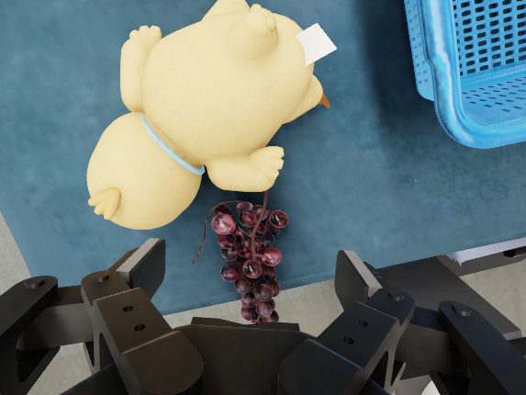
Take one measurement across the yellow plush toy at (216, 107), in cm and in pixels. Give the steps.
Real size ≈ 17.6 cm
Edges: (189, 204), (247, 3)
Apparent size = sqrt((247 - 189)^2 + (204 - 3)^2) = 209 px
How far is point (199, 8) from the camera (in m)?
0.284
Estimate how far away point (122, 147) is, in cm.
21.6
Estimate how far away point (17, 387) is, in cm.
7.9
